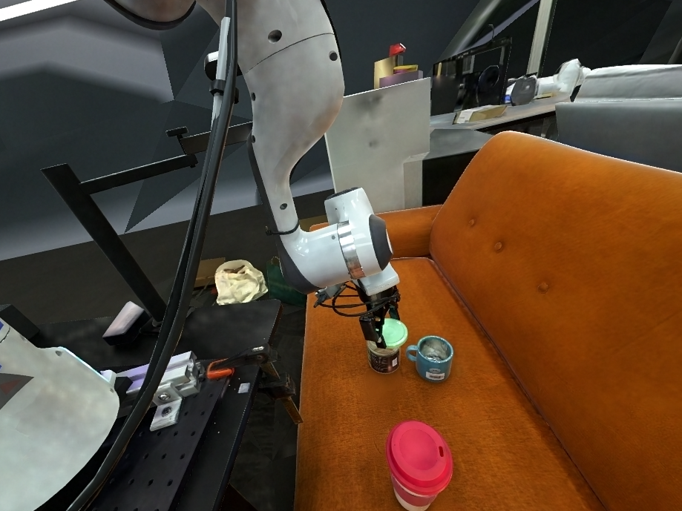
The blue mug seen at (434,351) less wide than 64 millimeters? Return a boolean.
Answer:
False
